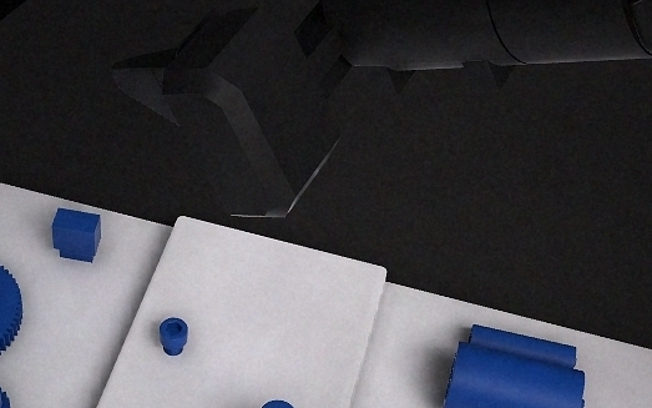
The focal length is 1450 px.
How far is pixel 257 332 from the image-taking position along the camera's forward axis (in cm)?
66.5

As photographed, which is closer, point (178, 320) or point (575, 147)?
point (178, 320)

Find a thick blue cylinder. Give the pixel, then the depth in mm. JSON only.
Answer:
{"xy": [511, 398], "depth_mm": 637}

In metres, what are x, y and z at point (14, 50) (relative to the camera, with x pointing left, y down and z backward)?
(0.172, -0.085, -0.799)

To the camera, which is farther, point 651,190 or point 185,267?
point 651,190

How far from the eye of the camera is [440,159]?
77.4 centimetres

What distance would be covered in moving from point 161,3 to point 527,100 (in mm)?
218

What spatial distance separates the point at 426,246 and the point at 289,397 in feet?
0.425

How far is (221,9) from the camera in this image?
836 millimetres

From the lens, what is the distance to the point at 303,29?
1.657ft

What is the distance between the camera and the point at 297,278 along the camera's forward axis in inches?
27.07

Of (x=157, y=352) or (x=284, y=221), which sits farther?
(x=284, y=221)

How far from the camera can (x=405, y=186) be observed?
759 mm

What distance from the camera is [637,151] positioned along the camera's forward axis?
2.597ft

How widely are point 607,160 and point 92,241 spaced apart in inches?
11.23

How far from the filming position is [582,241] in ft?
2.446

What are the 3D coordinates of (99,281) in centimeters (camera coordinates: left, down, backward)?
(10.9, 3.7, -69.3)

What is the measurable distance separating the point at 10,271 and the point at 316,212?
0.514 ft
